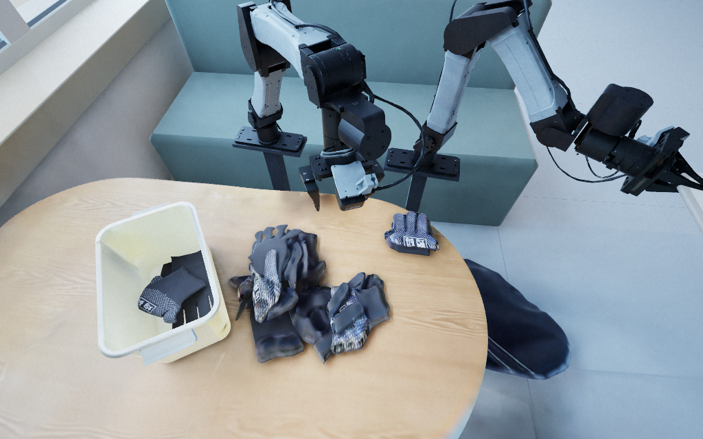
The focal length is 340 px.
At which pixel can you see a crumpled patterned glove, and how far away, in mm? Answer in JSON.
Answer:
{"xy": [351, 328], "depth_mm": 661}

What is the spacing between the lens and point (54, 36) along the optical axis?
3.921ft

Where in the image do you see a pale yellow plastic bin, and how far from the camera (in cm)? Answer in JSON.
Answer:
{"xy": [127, 276], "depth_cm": 66.6}

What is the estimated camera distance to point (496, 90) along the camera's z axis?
1460 millimetres

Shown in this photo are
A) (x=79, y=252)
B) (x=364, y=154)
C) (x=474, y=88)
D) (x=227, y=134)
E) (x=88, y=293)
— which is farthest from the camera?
(x=474, y=88)

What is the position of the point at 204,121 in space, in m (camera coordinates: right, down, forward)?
(-0.586, -0.389, 1.334)

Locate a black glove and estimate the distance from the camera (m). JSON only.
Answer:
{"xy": [313, 303], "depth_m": 0.681}

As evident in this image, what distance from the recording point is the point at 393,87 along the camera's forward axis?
1.471m

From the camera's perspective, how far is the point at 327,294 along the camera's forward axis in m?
0.707

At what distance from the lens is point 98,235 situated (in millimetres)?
639

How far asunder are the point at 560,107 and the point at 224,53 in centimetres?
136.7

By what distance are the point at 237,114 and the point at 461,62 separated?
981mm

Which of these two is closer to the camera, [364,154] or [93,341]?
[364,154]

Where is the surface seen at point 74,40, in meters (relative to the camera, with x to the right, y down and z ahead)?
(-0.971, -0.627, 1.176)

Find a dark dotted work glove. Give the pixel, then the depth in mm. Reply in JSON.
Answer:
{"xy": [158, 295], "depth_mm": 669}

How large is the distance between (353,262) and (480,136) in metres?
0.818

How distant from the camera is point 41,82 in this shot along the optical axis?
1027mm

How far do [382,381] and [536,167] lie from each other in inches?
38.86

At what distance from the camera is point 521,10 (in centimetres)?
58.3

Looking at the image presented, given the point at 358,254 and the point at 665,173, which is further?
the point at 358,254

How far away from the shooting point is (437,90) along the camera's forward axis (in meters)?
0.750
